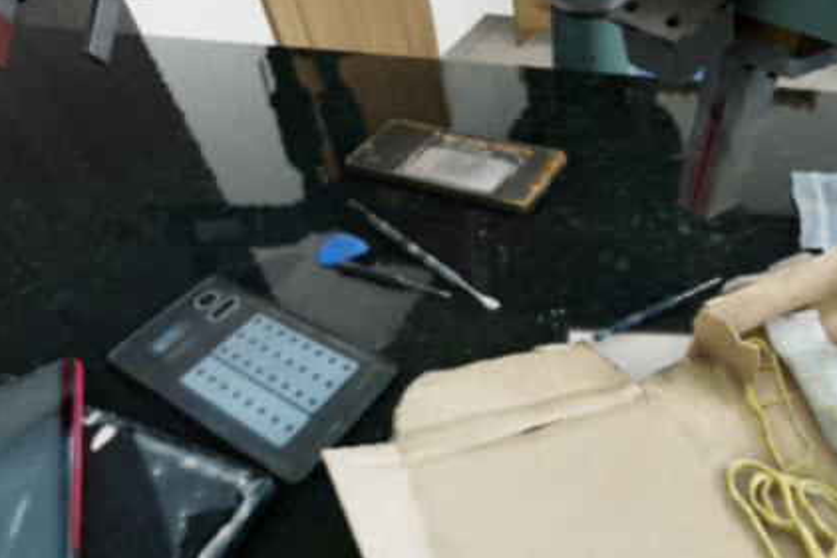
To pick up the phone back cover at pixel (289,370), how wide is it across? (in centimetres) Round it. About 8 cm
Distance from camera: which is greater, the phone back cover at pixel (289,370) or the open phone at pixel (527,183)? The open phone
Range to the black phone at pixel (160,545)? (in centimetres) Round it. About 25 cm
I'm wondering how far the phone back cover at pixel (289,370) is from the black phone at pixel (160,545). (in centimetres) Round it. About 10 cm
